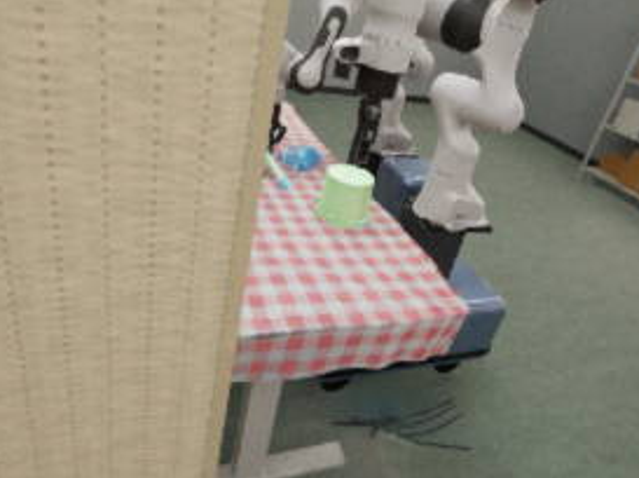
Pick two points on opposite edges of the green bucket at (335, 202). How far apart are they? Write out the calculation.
Physical size ≈ 16.5 cm
Edges: (337, 225), (356, 166)
Size in the image = sqrt((356 - 337)^2 + (225 - 166)^2) = 62 px
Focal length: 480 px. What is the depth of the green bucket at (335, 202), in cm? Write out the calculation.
Depth = focal length * physical size / size in the image = 480 * 16.5 / 62 = 127.7 cm
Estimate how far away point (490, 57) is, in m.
1.151
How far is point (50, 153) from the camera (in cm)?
54.6
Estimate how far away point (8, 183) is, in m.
0.546
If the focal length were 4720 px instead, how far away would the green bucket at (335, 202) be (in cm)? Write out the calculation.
Depth = focal length * physical size / size in the image = 4720 * 16.5 / 62 = 1256.1 cm
